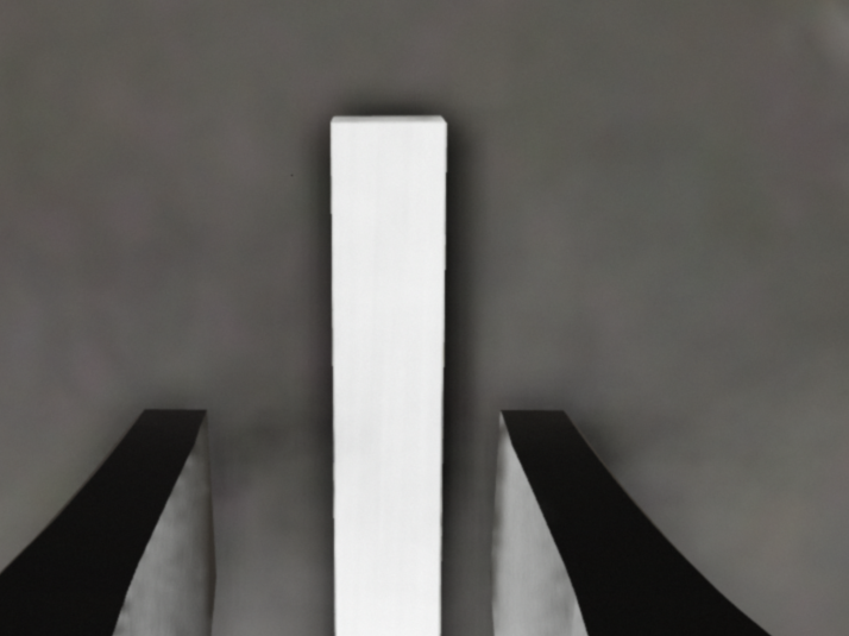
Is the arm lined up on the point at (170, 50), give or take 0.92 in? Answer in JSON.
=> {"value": false}
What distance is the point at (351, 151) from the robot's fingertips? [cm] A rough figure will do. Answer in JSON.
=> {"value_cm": 3}
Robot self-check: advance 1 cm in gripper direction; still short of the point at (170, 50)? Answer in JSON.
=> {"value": true}
